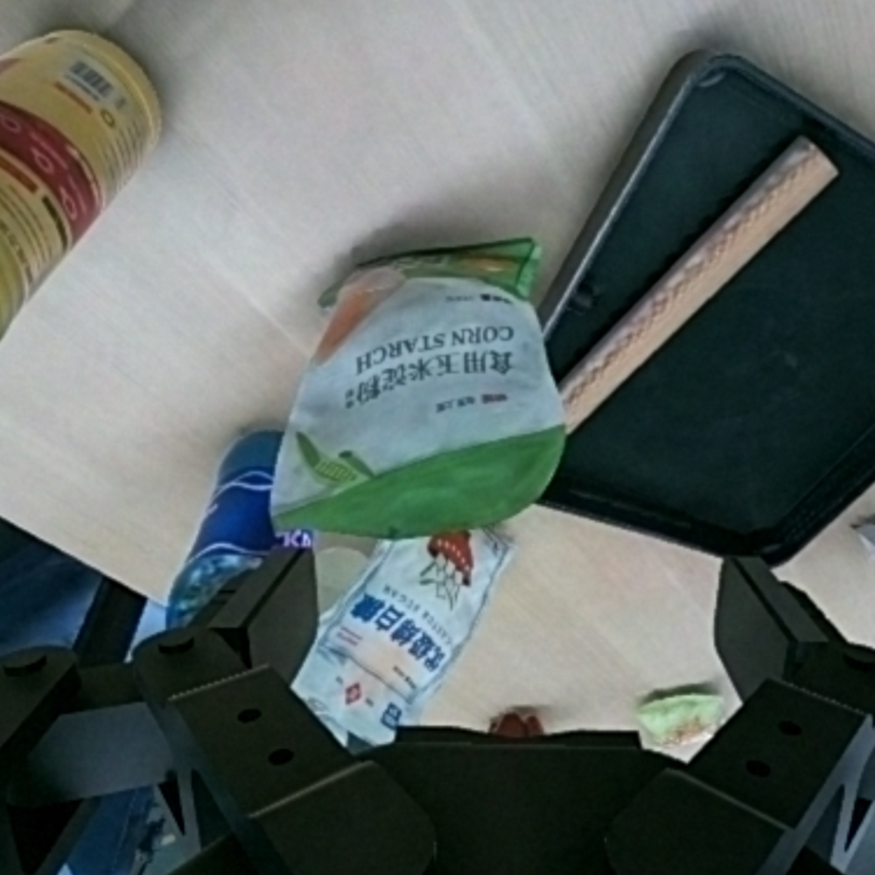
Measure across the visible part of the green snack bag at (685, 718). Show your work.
True span ≈ 8.0 cm
Endpoints: (648, 728), (720, 710)
Span in pixels = √((720 - 648)² + (728 - 710)²) = 74 px
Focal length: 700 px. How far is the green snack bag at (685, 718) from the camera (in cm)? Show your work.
Distance from the camera = focal length · true span / span in pixels = 700 · 8.0 / 74 = 75.7 cm
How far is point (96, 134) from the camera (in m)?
0.27
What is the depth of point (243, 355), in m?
0.43
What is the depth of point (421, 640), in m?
0.48
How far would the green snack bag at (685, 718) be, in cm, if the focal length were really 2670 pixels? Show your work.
Distance from the camera = focal length · true span / span in pixels = 2670 · 8.0 / 74 = 288.6 cm
